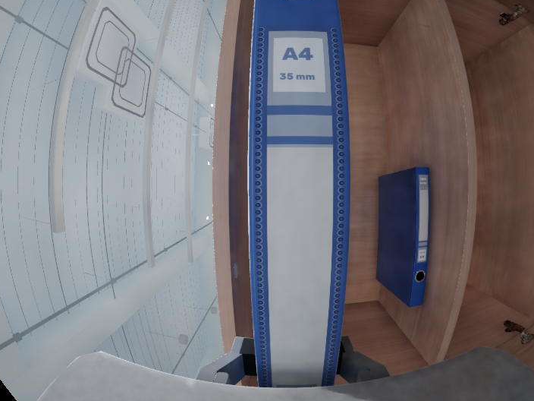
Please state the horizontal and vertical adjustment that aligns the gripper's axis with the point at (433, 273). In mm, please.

The gripper should go 314 mm to the right and 105 mm down.

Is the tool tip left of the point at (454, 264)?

Yes.

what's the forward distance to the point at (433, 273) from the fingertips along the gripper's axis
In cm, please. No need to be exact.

30 cm more.

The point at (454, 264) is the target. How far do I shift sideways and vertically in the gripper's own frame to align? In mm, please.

In the gripper's frame, pointing the fingers straight at the point at (454, 264) calls for a shift of 314 mm to the right and 64 mm down.

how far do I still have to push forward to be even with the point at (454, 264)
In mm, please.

236 mm ahead.

